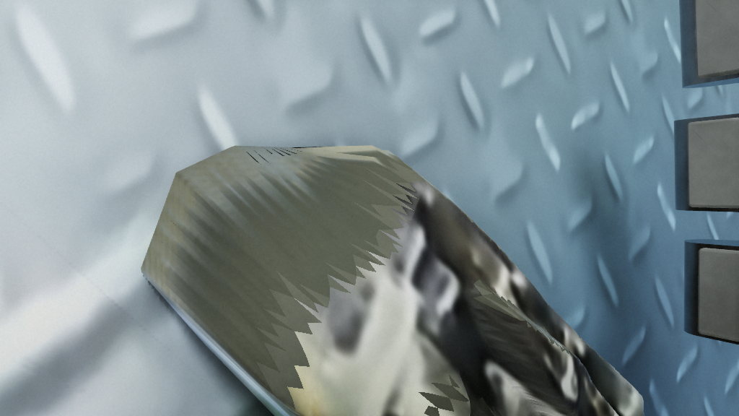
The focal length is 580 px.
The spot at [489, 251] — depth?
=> 155 mm
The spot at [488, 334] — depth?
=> 149 mm
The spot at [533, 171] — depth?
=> 222 mm
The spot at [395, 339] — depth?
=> 134 mm
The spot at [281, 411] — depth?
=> 131 mm
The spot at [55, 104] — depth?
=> 132 mm
